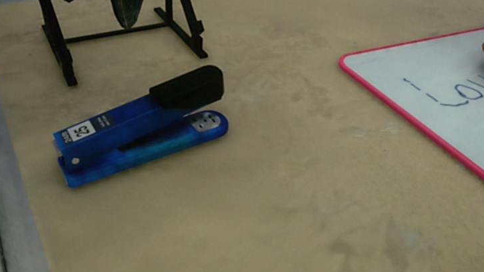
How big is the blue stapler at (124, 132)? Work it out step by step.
True span ≈ 14.3 cm
Edges: (57, 157), (221, 97)
Apparent span = √((221 - 57)² + (157 - 97)²) = 175 px
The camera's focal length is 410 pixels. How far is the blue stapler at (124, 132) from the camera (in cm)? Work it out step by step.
Distance = focal length · true span / apparent span = 410 · 14.3 / 175 = 33.5 cm
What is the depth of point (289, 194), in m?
0.323
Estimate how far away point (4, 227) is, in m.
0.319
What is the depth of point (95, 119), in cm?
31.8
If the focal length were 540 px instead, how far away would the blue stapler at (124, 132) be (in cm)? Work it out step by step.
Distance = focal length · true span / apparent span = 540 · 14.3 / 175 = 44.1 cm
